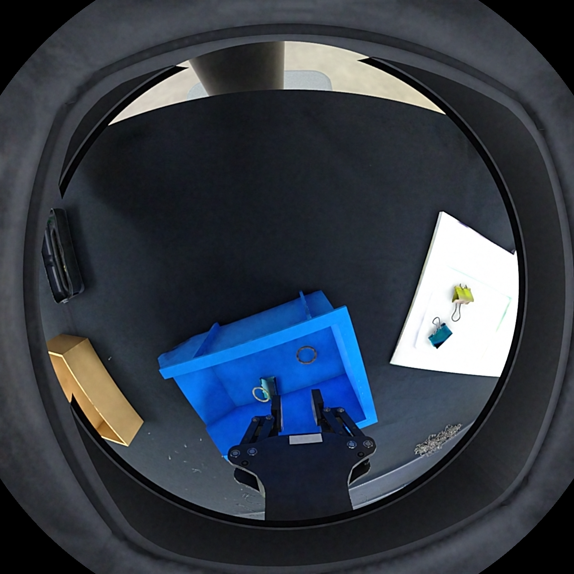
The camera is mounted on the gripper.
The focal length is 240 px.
Question: How far do you reckon the yellow binder clip seen at (462, 296) is from the teal binder clip seen at (441, 335)? Round it.
Answer: 5 cm

Question: Tell me how far into the scene the teal binder clip seen at (441, 335) sits, measured from the camera. Round it.
Answer: 22 cm

Question: How far would I have to move to get from the point at (366, 128) to the black open container seen at (52, 249) in a straight line? Round it.
Answer: 39 cm

Question: How far is the point at (490, 201) from where the picture was taken? Round it.
Answer: 20 cm

Question: How far is it from the point at (397, 228) over to the point at (513, 377)? Round it.
Answer: 23 cm

Question: depth from camera for the black open container seen at (52, 249)
Round it.
Answer: 19 cm

